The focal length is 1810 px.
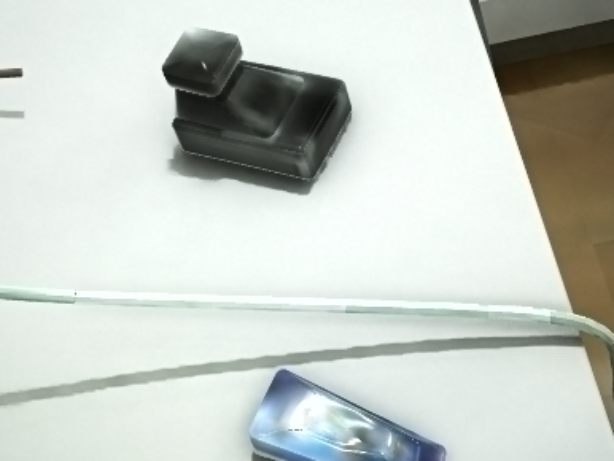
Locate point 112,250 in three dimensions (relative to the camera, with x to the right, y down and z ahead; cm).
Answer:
(-11.1, 1.1, 103.3)

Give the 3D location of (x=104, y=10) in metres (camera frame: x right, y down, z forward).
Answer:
(-0.132, -0.143, 1.172)

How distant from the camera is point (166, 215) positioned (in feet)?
3.429

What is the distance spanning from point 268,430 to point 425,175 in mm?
202

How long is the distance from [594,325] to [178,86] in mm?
275

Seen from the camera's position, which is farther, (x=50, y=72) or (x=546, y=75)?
(x=546, y=75)

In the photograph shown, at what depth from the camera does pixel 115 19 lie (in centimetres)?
116.4

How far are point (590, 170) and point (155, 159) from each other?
1289 mm

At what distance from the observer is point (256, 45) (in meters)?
1.131

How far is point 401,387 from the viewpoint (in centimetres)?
94.3

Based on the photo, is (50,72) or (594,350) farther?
(594,350)

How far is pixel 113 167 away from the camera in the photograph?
3.531ft

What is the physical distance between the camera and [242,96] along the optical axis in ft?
3.428

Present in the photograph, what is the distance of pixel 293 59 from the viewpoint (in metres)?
1.118

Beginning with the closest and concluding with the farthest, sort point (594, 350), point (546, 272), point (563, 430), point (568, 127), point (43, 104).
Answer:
point (563, 430) < point (546, 272) < point (43, 104) < point (594, 350) < point (568, 127)

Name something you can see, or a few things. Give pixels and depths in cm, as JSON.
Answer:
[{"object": "blue sachet", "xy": [309, 422], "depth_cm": 91.3}, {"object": "black block", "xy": [247, 124], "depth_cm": 103.8}]

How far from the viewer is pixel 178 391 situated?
960mm

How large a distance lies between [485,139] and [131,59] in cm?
23.7
